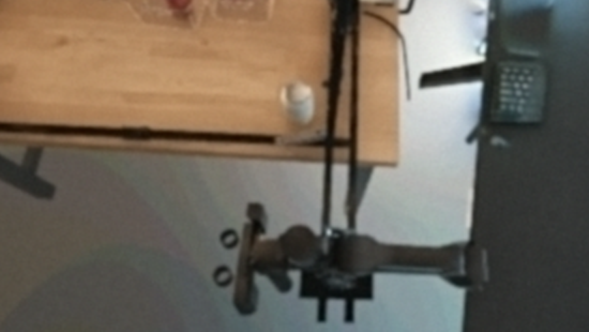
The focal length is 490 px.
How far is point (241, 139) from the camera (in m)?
1.10
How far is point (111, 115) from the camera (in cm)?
112.1
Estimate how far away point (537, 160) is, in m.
1.12
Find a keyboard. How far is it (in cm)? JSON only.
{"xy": [526, 81], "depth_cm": 118.7}
